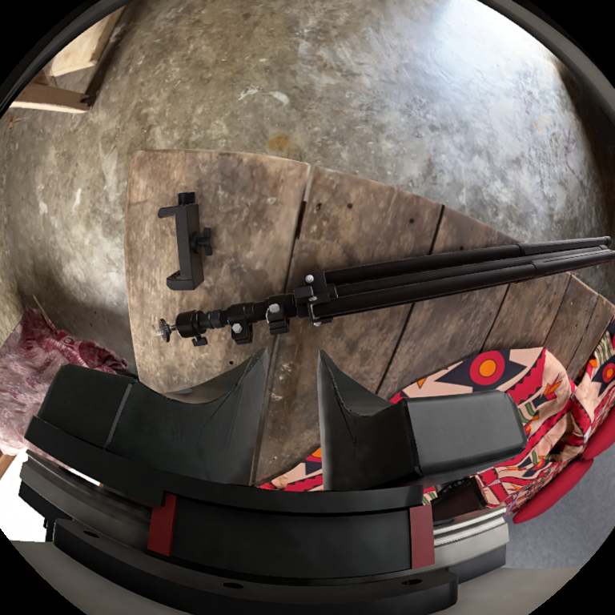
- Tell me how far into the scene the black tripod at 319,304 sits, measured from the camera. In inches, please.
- 9.1 inches
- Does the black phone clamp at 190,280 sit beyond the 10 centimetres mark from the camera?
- yep
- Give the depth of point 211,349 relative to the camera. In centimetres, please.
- 30.5 centimetres
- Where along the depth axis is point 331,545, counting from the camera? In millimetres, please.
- 19 millimetres
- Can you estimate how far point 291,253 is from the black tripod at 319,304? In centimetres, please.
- 6.8 centimetres
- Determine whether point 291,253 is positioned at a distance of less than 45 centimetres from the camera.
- yep
